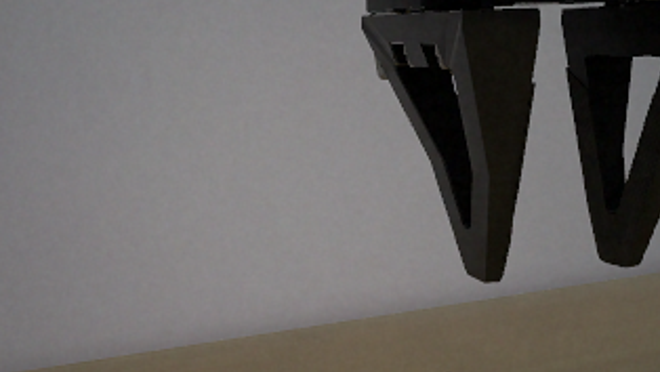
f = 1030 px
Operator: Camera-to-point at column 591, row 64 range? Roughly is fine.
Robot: 31 cm
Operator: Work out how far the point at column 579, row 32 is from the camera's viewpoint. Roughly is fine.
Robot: 31 cm
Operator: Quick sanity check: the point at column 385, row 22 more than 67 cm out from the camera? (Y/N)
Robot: N
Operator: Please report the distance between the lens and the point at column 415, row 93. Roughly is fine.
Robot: 29 cm
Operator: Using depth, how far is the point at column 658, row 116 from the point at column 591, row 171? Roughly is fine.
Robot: 4 cm
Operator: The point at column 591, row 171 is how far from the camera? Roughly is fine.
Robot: 31 cm
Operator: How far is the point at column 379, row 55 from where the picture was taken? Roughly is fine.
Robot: 30 cm
